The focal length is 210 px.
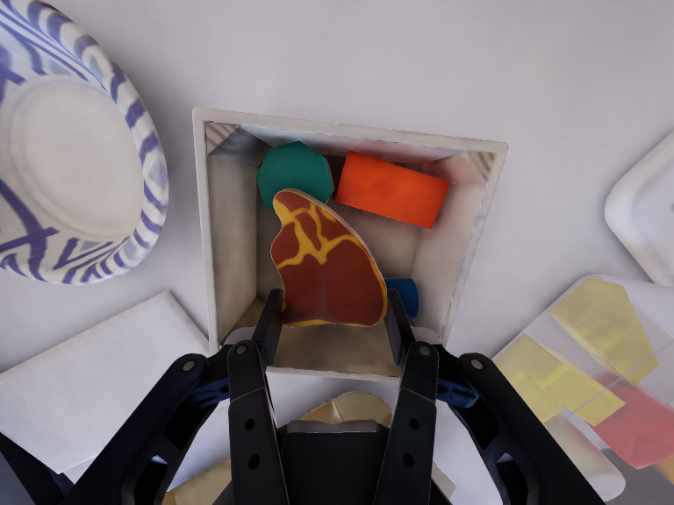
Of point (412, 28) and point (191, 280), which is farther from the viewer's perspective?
point (191, 280)

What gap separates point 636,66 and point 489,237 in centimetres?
12.9

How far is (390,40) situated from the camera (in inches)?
5.11

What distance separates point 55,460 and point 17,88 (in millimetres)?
343

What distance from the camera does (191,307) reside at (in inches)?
7.20

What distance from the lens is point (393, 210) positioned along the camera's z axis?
0.124m

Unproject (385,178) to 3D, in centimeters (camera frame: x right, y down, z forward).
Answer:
(2.7, -4.1, 11.9)

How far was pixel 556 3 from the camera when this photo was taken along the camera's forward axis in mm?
124

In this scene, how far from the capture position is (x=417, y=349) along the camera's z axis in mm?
90

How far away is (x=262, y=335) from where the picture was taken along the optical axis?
0.098 metres

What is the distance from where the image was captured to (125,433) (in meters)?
0.065

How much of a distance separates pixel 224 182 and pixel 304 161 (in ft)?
0.138

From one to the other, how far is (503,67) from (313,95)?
11.9 cm

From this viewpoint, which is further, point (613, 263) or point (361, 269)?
point (613, 263)

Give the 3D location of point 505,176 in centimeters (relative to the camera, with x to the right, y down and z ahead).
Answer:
(11.9, -5.4, 15.1)

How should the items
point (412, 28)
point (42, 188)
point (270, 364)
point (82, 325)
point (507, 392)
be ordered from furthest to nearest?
point (82, 325) → point (42, 188) → point (412, 28) → point (270, 364) → point (507, 392)

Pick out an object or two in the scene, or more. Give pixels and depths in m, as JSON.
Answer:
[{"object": "orange-red block", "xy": [377, 181], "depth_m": 0.120}, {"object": "green block", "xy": [299, 163], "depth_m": 0.108}, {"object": "brown toy food slice", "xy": [331, 286], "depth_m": 0.121}]

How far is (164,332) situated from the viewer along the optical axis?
0.180 meters
